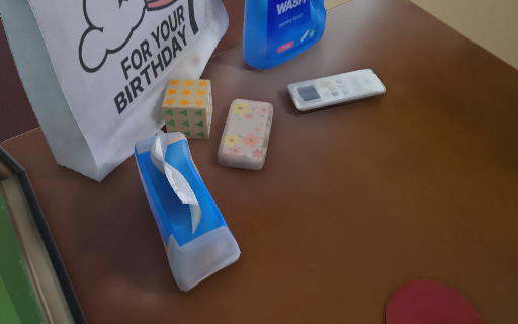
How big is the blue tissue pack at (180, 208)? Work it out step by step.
Actual size ≈ 15.5 cm
Edge pixels: (146, 137), (212, 274)
Size in pixels = √((212 − 146)² + (274 − 137)²) = 152 px
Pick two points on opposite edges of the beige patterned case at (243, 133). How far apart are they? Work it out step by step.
Actual size ≈ 5.8 cm
Edge pixels: (223, 130), (268, 138)
Size in pixels = √((268 − 223)² + (138 − 130)²) = 46 px
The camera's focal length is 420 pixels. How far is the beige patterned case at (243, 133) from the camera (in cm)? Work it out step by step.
Depth = focal length × actual size ÷ size in pixels = 420 × 5.8 ÷ 46 = 53.0 cm
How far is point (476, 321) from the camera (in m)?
0.406
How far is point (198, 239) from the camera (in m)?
0.372
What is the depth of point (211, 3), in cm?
61.3
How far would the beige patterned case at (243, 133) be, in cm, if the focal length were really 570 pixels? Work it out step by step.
Depth = focal length × actual size ÷ size in pixels = 570 × 5.8 ÷ 46 = 71.9 cm
